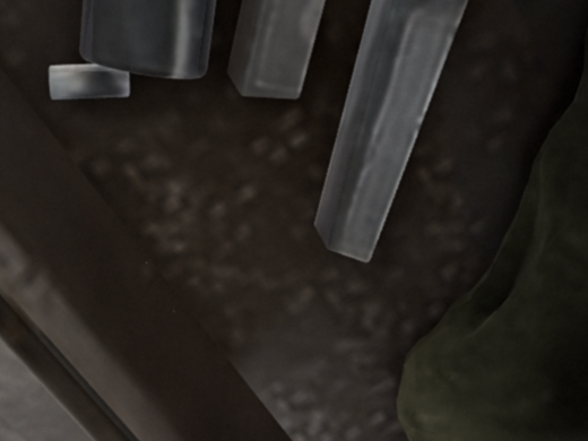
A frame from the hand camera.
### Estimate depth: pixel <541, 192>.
15.4 cm

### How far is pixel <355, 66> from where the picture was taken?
14.6 cm

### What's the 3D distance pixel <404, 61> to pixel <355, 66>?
1.3 cm

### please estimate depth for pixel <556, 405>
14.6 cm

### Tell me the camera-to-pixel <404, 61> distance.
13.6 cm

